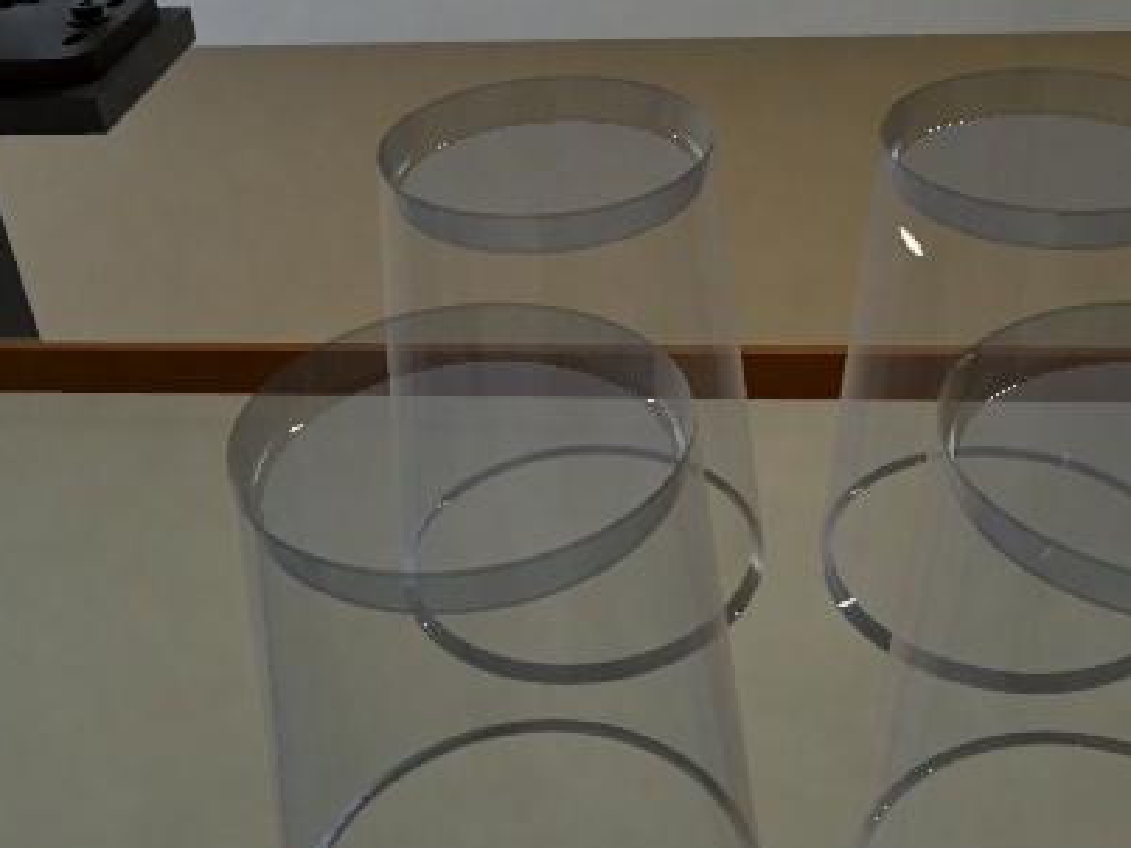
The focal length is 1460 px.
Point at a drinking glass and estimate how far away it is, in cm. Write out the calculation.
Pixel: (557, 829)
Edge pixels: (264, 746), (735, 682)
Apparent span = √((735 - 264)² + (746 - 682)²) = 475 px
Actual span ≈ 5.5 cm
Distance = focal length · actual span / apparent span = 1460 · 5.5 / 475 = 16.9 cm
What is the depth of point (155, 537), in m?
0.285
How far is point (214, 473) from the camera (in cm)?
30.2
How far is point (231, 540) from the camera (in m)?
0.283
